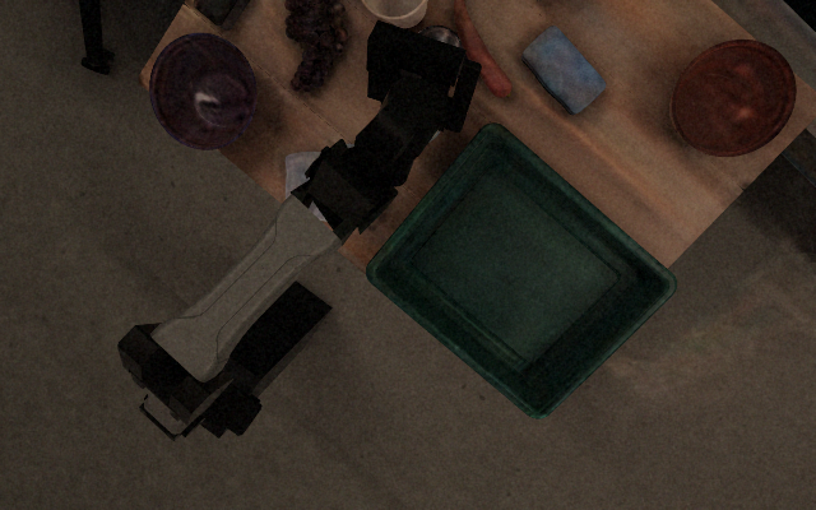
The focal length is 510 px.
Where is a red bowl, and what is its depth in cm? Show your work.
Pixel: (704, 109)
Opposite edges: (694, 58), (773, 138)
Size in the image = sqrt((773 - 694)^2 + (138 - 58)^2) = 112 px
True size: about 14.0 cm
Distance from the camera = focal length * true size / size in the image = 510 * 14.0 / 112 = 63.8 cm
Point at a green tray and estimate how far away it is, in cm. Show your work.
Pixel: (525, 227)
Opposite edges: (425, 195), (613, 354)
Size in the image = sqrt((613 - 425)^2 + (354 - 195)^2) = 246 px
True size: about 33.4 cm
Distance from the camera = focal length * true size / size in the image = 510 * 33.4 / 246 = 69.2 cm
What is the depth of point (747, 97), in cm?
67.7
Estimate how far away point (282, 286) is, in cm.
47.6
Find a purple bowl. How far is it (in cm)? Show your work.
Pixel: (189, 79)
Opposite edges: (203, 33), (203, 150)
Size in the image = 150 - 33 = 117 px
True size: about 15.9 cm
Distance from the camera = focal length * true size / size in the image = 510 * 15.9 / 117 = 69.3 cm
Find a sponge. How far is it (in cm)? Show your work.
Pixel: (569, 64)
Opposite edges: (534, 39), (591, 103)
Size in the image = sqrt((591 - 534)^2 + (103 - 39)^2) = 86 px
True size: about 11.3 cm
Distance from the camera = focal length * true size / size in the image = 510 * 11.3 / 86 = 67.0 cm
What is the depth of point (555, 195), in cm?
73.0
